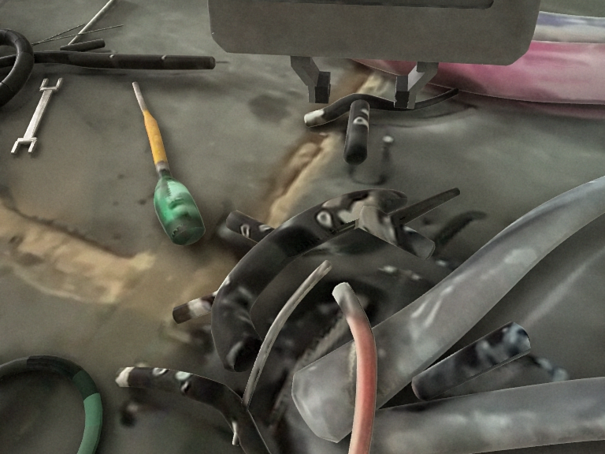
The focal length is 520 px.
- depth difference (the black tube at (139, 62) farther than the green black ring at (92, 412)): 18 centimeters.
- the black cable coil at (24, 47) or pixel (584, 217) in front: Pixel (584, 217).
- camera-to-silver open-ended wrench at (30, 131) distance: 46 centimeters.
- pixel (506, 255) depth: 32 centimeters.
